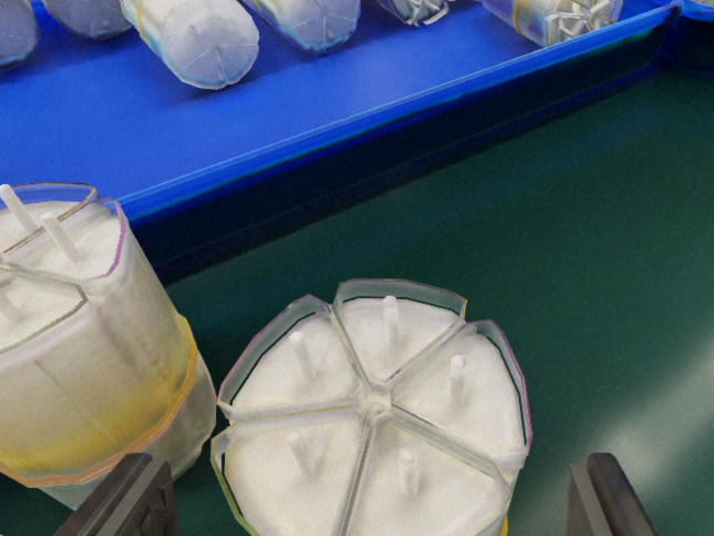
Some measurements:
1. What is the range offset of pixel (51, 230) behind pixel (301, 535)?
A) 2.6 centimeters
B) 0.7 centimeters
C) 1.3 centimeters
D) 0.3 centimeters
A)
2. What is the range offset of pixel (148, 169) behind pixel (461, 330)?
A) 12.4 centimeters
B) 23.1 centimeters
C) 6.6 centimeters
D) 43.1 centimeters
A)
3. What is the range offset of pixel (139, 83) behind pixel (46, 422)?
A) 27.4 centimeters
B) 52.2 centimeters
C) 14.3 centimeters
D) 7.5 centimeters
C)
4. What's the z-distance of pixel (157, 113) from the camera?
A) 93.7 centimeters
B) 22.3 centimeters
C) 45.7 centimeters
B)
